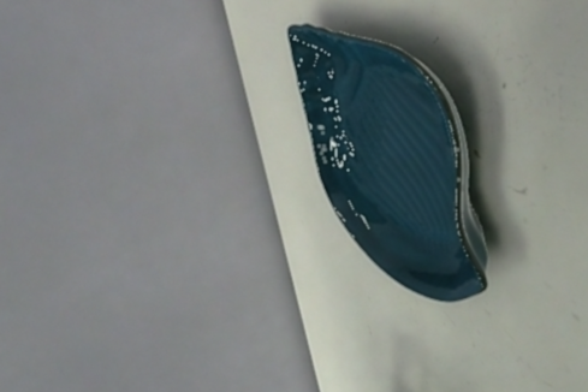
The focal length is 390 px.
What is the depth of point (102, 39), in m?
0.453
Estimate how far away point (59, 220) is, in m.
0.456
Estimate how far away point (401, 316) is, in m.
0.341
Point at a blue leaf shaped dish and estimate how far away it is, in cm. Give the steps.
Pixel: (403, 179)
Edge pixels: (364, 37), (423, 296)
Apparent size = √((423 − 364)² + (296 − 37)²) = 266 px
Real size ≈ 16.6 cm
Distance from the camera = focal length × real size / apparent size = 390 × 16.6 / 266 = 24.3 cm
